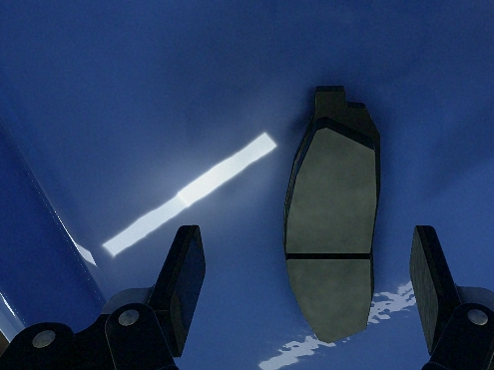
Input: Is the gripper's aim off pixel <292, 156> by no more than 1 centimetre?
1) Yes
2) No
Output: 2)
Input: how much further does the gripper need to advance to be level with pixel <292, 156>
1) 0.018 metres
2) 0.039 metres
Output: 1)
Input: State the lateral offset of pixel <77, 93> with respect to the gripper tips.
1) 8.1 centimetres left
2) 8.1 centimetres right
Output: 1)
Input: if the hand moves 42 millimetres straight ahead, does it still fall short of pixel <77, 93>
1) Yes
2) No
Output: 2)
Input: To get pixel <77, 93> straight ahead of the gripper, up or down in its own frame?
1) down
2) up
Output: 2)
